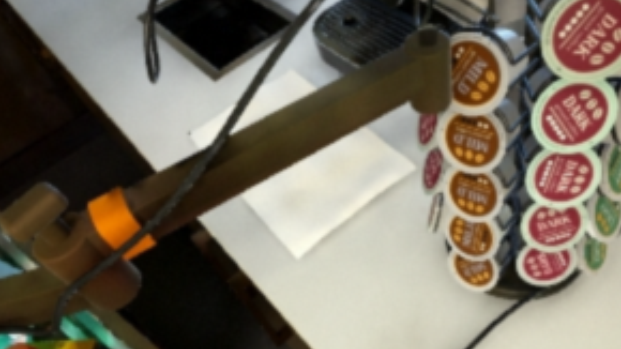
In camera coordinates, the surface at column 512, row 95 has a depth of 47.3 centimetres.
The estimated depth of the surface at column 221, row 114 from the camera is 79.5 centimetres.
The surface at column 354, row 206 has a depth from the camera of 62.6 centimetres.
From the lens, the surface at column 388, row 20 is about 78.0 centimetres away.
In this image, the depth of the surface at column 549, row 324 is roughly 48.9 centimetres.
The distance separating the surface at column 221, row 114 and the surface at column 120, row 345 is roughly 34.1 centimetres.
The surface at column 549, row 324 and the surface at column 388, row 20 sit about 48.1 centimetres from each other.
